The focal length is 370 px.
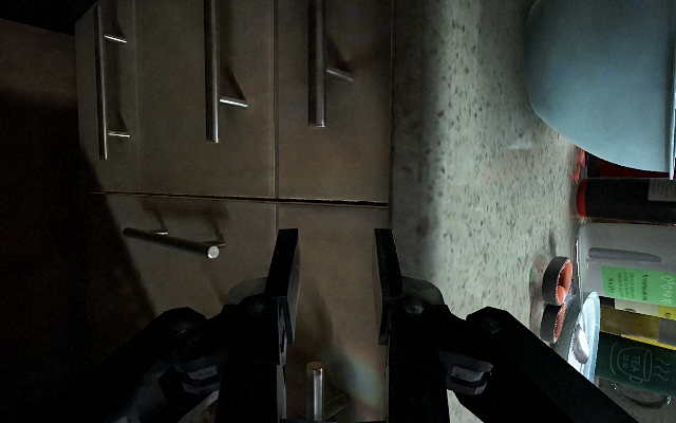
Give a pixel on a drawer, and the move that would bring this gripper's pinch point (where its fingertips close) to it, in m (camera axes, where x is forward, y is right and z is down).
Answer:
[104, 76], offset (0.359, -0.317, -0.197)

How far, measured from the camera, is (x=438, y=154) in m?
0.18

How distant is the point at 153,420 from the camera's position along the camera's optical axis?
96 millimetres

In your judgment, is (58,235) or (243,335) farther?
(58,235)

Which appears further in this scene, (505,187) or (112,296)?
(112,296)

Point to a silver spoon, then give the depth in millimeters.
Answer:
(580, 355), 423 millimeters

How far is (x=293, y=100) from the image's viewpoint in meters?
0.30

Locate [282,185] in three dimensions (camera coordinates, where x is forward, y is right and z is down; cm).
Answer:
(31.0, -4.6, -2.2)

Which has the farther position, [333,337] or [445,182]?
[333,337]

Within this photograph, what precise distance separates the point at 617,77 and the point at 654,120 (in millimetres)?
30

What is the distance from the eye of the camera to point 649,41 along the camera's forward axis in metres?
0.18

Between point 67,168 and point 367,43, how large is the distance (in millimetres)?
791

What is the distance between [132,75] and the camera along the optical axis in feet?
1.69

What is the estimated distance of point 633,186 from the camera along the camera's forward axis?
15.03 inches

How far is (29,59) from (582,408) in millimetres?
977

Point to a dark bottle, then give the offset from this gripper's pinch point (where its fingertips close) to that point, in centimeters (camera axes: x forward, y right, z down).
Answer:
[614,201], offset (24.5, 29.1, -2.5)

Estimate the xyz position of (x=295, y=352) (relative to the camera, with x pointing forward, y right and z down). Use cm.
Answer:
(30.9, -3.6, 11.7)

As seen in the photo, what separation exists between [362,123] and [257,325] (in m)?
0.18

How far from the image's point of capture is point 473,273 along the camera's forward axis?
215 mm

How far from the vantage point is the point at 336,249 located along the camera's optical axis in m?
0.27
